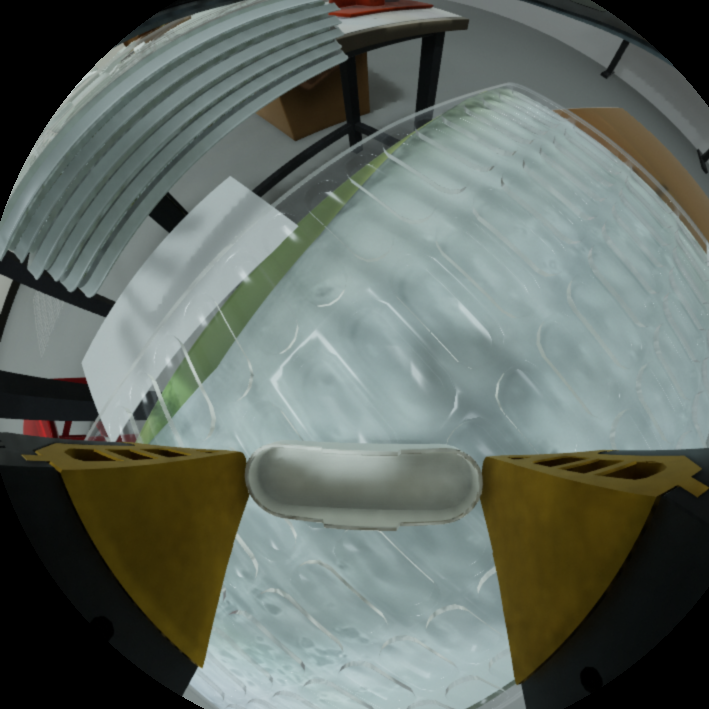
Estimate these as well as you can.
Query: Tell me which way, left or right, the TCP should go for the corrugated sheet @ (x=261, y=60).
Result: Left
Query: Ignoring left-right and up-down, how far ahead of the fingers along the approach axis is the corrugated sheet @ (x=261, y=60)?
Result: Approximately 5.4 centimeters
